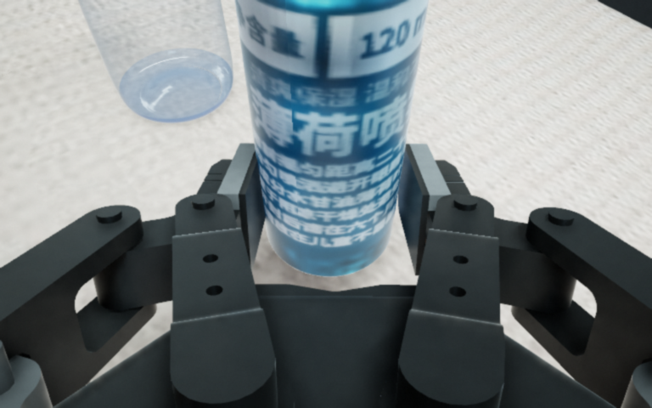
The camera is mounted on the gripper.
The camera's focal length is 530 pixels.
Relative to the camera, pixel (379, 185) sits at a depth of 13.4 cm.
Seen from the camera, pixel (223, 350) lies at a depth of 6.4 cm.
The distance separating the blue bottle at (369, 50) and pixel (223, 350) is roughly 6.3 cm.
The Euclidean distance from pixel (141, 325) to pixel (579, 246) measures 9.0 cm.
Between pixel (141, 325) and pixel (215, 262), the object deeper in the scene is pixel (141, 325).
